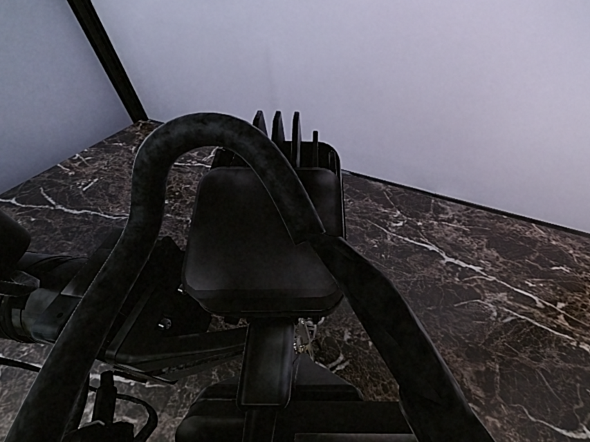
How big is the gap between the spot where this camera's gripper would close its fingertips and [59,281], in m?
0.151

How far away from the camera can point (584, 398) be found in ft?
0.864

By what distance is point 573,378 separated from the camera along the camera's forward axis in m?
0.277

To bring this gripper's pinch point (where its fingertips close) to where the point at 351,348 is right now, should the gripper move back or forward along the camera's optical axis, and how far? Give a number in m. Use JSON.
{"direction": "forward", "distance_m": 0.175}

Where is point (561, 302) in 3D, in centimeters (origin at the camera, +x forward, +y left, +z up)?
(33.7, -38.3, -11.6)

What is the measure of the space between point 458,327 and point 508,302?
0.091m

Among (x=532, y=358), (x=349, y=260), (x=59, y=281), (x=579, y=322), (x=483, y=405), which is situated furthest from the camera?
(x=579, y=322)

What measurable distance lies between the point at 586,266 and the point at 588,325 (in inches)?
4.42

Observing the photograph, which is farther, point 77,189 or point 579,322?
point 77,189

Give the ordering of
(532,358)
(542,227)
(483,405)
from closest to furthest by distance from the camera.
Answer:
(483,405)
(532,358)
(542,227)

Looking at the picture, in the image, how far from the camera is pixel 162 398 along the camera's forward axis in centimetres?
30.4

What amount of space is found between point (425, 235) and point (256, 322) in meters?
0.441

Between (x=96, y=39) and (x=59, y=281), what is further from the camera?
(x=96, y=39)

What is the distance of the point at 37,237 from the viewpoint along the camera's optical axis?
483mm

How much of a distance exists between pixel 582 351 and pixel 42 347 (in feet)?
2.214

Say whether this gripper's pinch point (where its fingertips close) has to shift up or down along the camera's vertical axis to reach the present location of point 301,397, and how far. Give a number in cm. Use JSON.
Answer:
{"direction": "up", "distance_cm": 3.2}

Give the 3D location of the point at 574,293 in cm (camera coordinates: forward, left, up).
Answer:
(34.3, -41.1, -10.7)

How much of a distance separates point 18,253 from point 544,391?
491 mm

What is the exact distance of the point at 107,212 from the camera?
516 mm

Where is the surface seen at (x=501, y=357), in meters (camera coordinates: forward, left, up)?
(0.298, -0.257, -0.169)

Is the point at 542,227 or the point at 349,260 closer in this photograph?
the point at 349,260

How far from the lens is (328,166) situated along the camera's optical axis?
7.2cm

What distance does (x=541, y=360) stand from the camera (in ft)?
0.959

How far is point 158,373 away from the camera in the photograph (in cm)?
16.0

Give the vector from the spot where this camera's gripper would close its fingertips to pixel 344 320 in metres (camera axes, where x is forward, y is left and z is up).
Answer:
(0.200, -0.066, -0.052)

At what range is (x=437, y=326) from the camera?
1.082ft

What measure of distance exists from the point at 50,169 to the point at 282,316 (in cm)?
77.4
